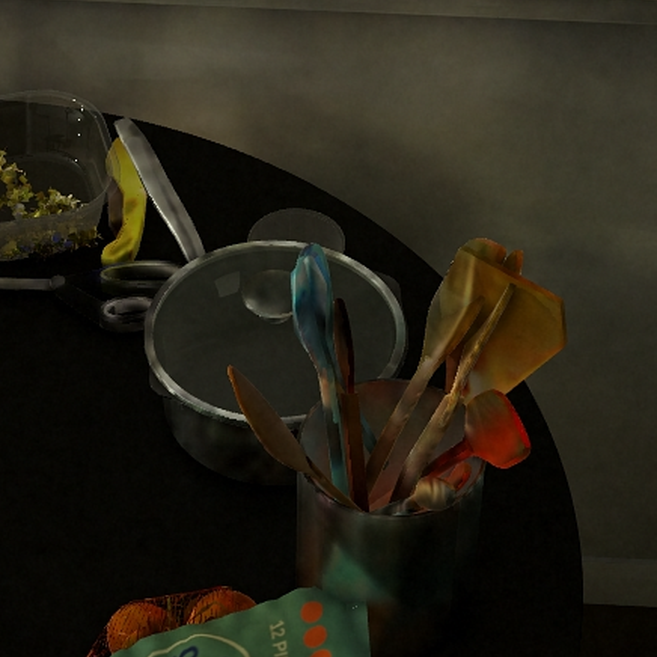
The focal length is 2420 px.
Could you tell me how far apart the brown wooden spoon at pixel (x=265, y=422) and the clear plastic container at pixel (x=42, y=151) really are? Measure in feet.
2 feet
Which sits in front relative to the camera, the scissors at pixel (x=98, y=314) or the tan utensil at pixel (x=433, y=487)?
The tan utensil
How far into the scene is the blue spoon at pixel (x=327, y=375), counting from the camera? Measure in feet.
6 feet
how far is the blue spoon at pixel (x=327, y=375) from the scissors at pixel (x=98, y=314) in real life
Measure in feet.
1 foot
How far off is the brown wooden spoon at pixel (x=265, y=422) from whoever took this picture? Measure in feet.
5 feet
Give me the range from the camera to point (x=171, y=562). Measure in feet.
6 feet
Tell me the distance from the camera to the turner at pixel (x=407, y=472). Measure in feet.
6 feet
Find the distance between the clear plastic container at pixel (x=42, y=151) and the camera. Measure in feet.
7 feet
